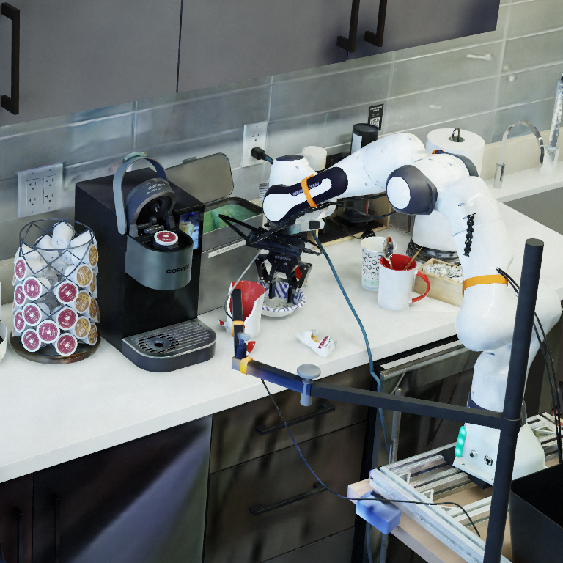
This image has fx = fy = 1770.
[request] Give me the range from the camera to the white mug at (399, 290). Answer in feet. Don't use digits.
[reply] fourteen feet
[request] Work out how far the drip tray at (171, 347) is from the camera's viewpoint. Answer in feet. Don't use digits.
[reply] thirteen feet
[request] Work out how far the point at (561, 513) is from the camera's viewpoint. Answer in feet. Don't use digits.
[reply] twelve feet
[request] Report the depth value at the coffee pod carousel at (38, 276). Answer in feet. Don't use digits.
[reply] thirteen feet
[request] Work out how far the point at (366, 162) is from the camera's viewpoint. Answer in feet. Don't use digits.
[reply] twelve feet
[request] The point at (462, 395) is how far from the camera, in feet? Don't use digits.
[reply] fourteen feet
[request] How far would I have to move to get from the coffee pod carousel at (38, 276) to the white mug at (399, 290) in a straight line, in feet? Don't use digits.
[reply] three feet
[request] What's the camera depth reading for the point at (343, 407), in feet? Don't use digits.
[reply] thirteen feet
